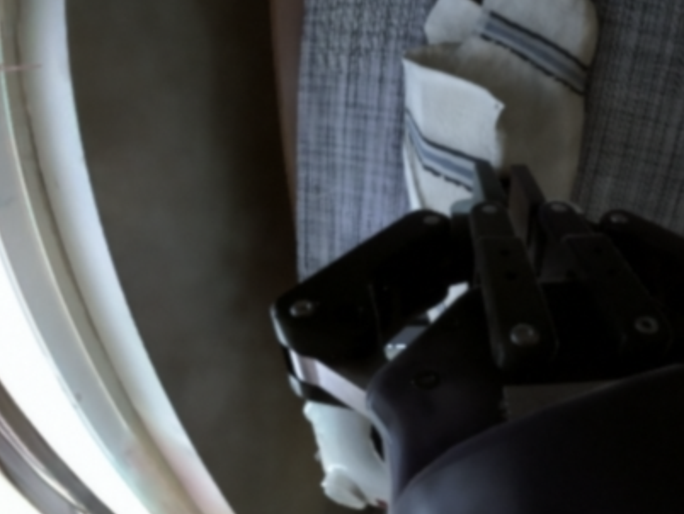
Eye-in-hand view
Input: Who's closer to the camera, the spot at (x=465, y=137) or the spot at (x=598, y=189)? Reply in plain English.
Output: Of the spot at (x=465, y=137) and the spot at (x=598, y=189), the one in front from the camera's view is the spot at (x=465, y=137).
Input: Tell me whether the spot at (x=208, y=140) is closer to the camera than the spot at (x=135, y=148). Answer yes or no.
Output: no
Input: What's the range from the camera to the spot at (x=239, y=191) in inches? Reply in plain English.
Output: The spot at (x=239, y=191) is at a depth of 15.4 inches.
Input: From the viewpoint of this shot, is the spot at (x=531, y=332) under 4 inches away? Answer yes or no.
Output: yes
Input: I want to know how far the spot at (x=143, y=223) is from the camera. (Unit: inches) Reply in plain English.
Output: From the lens, the spot at (x=143, y=223) is about 11.6 inches away.
